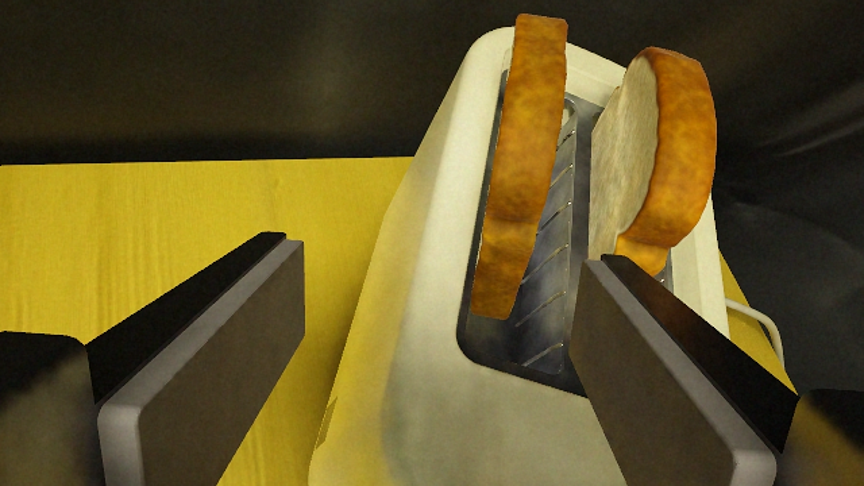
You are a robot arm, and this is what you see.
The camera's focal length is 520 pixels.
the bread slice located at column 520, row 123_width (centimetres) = 1.7
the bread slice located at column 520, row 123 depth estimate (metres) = 0.146
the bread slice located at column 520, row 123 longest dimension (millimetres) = 110
